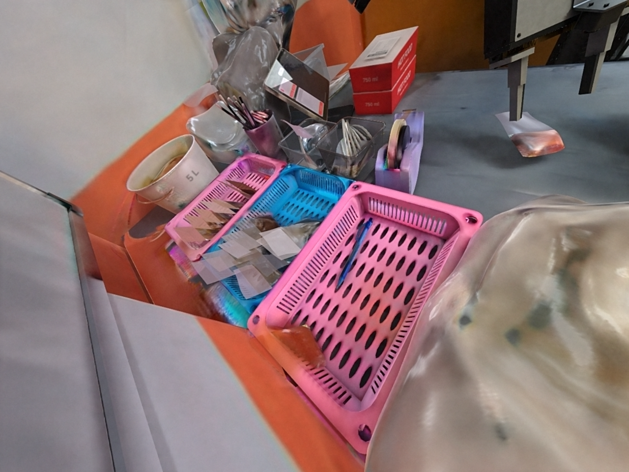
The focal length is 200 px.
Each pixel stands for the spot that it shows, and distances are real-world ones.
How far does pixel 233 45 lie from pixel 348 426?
2.873 ft

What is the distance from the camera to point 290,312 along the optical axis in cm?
32.2

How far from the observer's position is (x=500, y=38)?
25.1 centimetres

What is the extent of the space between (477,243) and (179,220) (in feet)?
2.01

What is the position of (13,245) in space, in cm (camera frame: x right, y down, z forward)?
(-19.3, 0.6, 12.7)

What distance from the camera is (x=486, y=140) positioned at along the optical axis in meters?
0.40

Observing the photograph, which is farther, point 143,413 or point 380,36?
point 380,36

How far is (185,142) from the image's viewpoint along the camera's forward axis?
2.025ft

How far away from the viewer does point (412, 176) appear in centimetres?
34.4

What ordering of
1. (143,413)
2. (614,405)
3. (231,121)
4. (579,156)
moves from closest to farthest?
(143,413) → (614,405) → (579,156) → (231,121)

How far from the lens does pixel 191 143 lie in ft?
2.01

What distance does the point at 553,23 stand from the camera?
0.23m

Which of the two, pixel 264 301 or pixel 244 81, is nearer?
pixel 264 301

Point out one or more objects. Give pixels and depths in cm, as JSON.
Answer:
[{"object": "blue pen", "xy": [354, 252], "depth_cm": 33.7}, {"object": "sauce sachet", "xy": [535, 142], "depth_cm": 32.1}, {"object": "blue basket", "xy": [292, 171], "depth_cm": 48.4}, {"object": "pink basket", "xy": [364, 407], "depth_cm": 21.6}]

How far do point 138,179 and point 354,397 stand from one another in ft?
2.48

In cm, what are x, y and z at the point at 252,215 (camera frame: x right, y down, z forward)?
(-14.2, -4.8, 45.4)

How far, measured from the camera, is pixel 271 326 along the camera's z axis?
0.30m

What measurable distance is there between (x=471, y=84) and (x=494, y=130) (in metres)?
0.19
